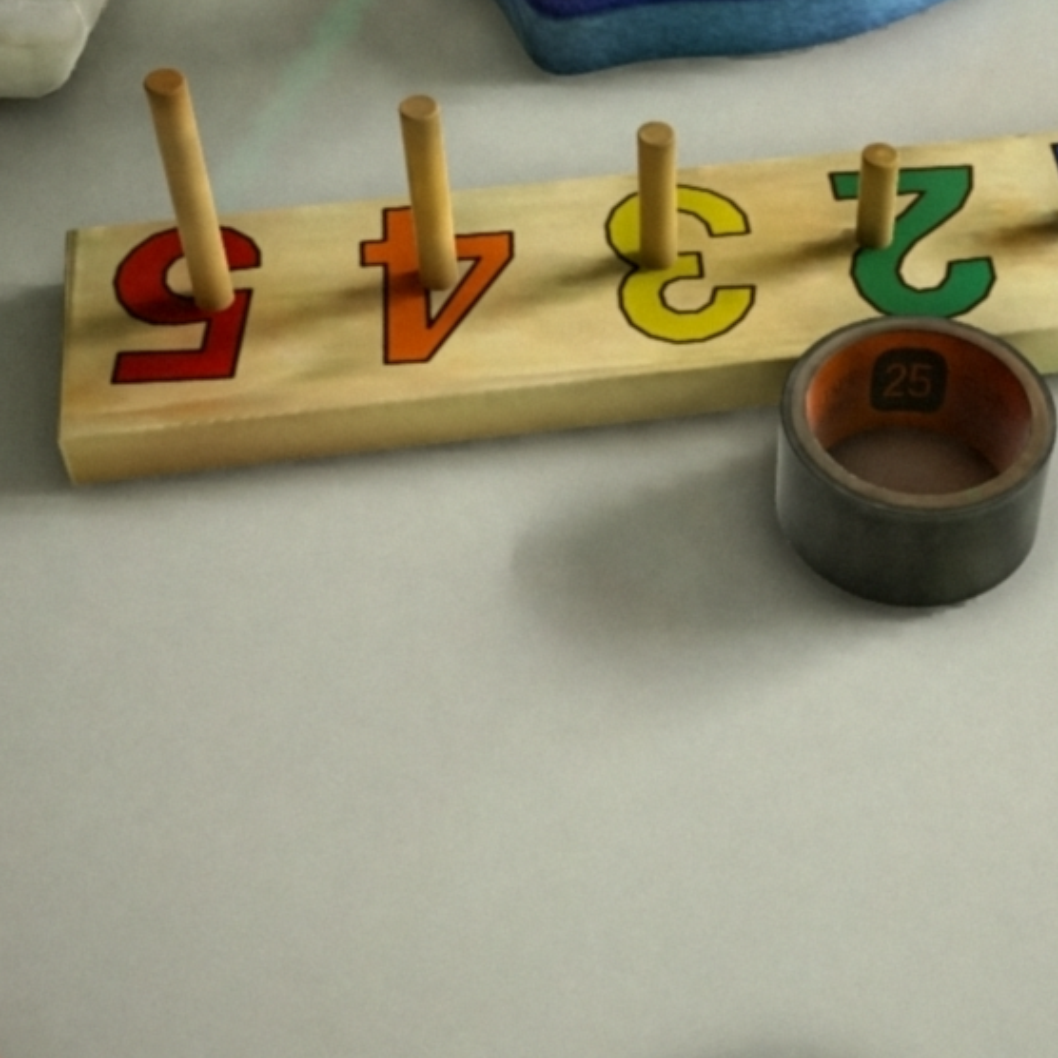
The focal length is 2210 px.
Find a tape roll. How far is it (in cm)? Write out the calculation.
Position in the image: (908, 389)
Opposite edges: (907, 606), (925, 316)
Apparent span = sqrt((925 - 907)^2 + (606 - 316)^2) = 291 px
Real span: about 5.1 cm
Distance from the camera = focal length * real span / apparent span = 2210 * 5.1 / 291 = 38.7 cm
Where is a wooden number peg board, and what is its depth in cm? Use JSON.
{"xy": [697, 257], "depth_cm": 41.1}
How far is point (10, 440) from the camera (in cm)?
39.6
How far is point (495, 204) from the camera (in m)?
0.419
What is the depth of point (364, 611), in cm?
37.3
